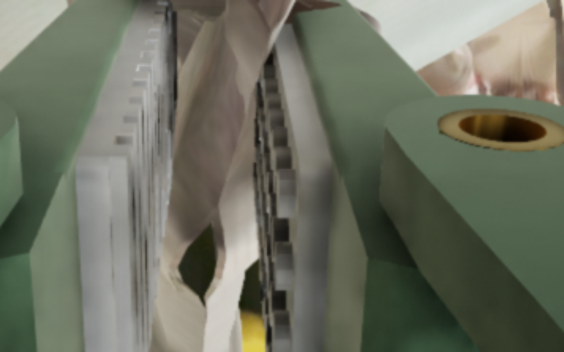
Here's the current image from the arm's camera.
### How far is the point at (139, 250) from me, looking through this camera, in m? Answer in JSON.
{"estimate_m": 0.07}

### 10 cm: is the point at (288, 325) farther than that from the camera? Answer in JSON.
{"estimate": false}

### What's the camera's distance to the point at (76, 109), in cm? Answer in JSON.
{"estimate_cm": 6}

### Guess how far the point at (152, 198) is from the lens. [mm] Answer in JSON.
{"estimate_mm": 78}

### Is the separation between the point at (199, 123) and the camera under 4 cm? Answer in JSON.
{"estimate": false}

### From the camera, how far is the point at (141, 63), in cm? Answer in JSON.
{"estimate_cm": 8}

